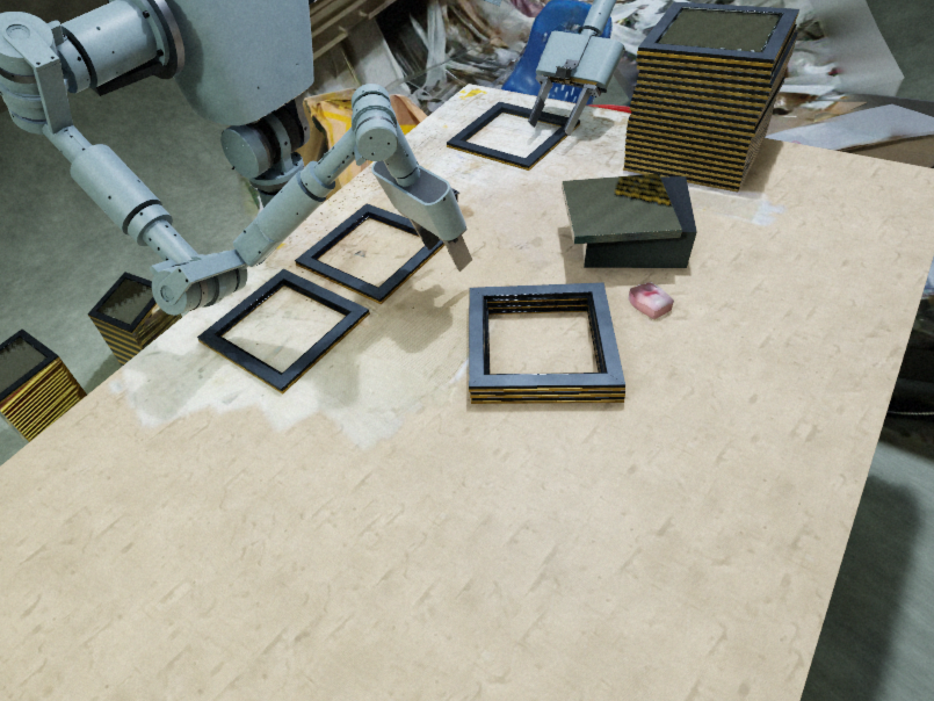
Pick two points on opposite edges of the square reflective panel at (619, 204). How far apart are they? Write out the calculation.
Physical size ≈ 15.9 cm
Opposite edges: (568, 208), (670, 202)
Size in the image = sqrt((670 - 568)^2 + (208 - 202)^2) = 102 px
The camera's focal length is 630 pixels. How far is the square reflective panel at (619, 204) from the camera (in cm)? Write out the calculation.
Distance from the camera = focal length * physical size / size in the image = 630 * 15.9 / 102 = 98.2 cm
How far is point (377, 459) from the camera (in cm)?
86.4
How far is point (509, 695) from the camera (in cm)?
64.5
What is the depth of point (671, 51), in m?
1.055
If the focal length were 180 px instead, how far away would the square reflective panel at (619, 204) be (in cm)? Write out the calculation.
Distance from the camera = focal length * physical size / size in the image = 180 * 15.9 / 102 = 28.1 cm
